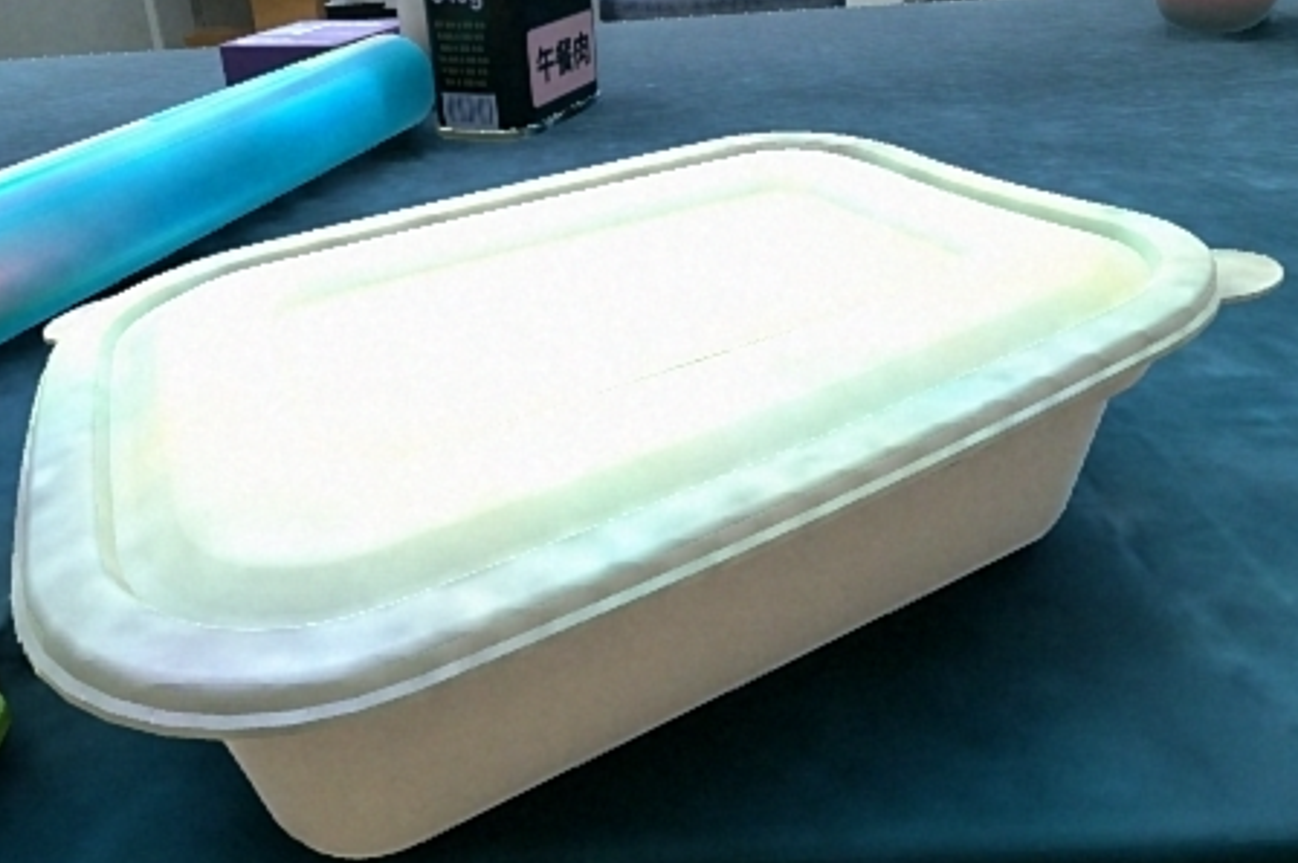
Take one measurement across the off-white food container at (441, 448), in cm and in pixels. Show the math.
Real span: about 18.4 cm
Opposite edges: (11, 556), (1236, 250)
Apparent span = sqrt((1236 - 11)^2 + (556 - 250)^2) = 1263 px
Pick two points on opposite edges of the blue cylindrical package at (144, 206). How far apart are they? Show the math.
Real span: about 4.5 cm
Opposite edges: (116, 127), (163, 257)
Apparent span = sqrt((163 - 116)^2 + (257 - 127)^2) = 138 px
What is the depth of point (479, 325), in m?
0.192
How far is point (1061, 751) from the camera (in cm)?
16.2
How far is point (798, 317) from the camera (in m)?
0.188
